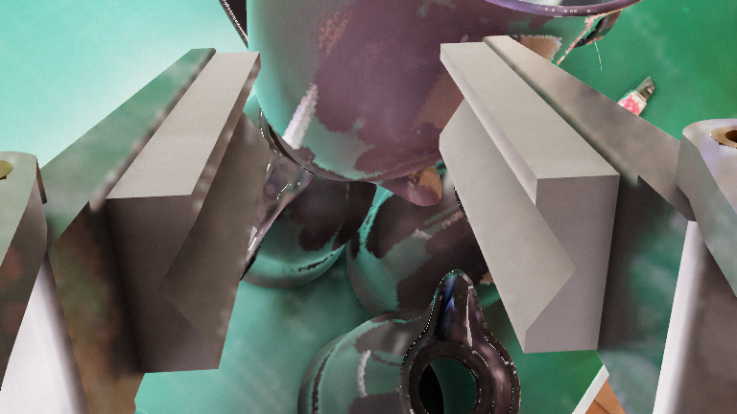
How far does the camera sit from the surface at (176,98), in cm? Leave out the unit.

8.7

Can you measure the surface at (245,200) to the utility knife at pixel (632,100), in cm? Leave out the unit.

72.4

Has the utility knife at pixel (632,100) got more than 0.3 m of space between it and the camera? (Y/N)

Y

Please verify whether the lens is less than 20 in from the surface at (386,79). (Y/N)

Y

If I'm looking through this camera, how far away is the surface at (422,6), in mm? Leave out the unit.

184

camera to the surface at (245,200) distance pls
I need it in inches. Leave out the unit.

3.8

